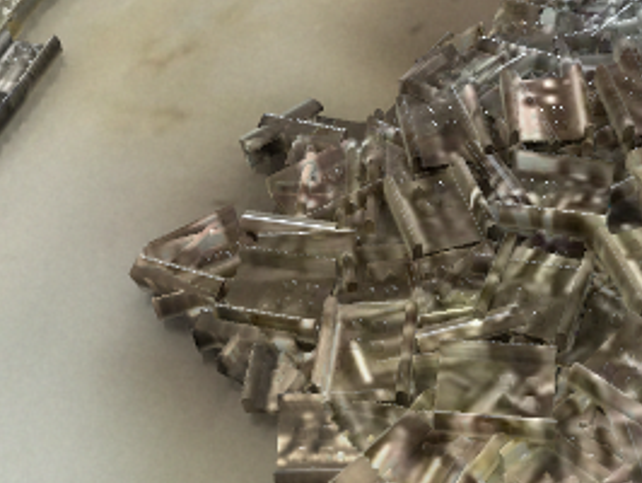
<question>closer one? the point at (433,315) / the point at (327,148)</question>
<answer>point at (433,315)</answer>
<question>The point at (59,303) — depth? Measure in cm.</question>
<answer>15.4</answer>
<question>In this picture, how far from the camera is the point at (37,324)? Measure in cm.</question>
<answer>15.2</answer>
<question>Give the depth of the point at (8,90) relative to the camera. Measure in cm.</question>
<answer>19.0</answer>
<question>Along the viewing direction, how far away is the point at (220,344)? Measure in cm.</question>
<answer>14.4</answer>
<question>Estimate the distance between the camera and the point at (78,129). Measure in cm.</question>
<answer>18.2</answer>
